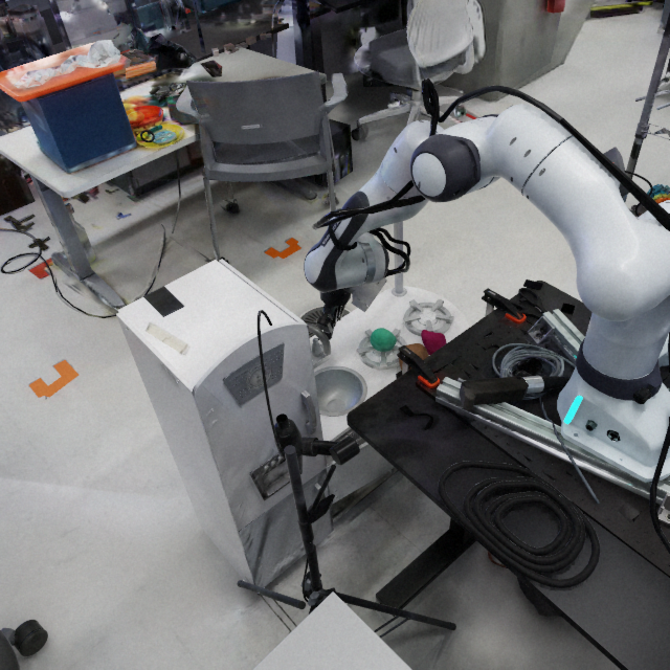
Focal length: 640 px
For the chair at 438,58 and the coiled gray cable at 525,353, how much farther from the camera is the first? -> Around 1750 mm deeper.
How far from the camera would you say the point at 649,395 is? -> It's roughly 975 mm from the lens.
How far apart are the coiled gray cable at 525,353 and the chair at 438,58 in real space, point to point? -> The distance is about 2207 mm.
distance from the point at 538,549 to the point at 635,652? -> They're about 182 mm apart.
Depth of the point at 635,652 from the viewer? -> 899 mm.
